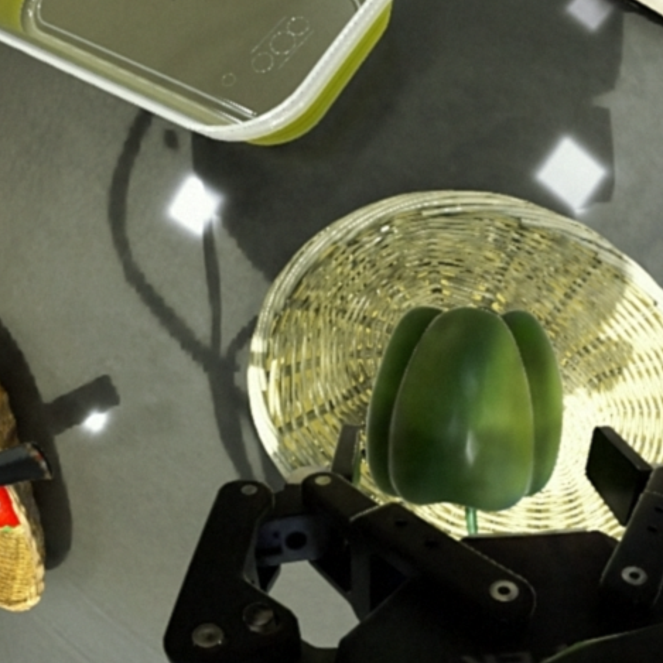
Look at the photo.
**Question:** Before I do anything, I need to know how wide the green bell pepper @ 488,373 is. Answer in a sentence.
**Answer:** I'd put it at 7.8 cm.

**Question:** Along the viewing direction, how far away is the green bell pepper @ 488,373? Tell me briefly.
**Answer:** Roughly 14.9 cm from the viewpoint.

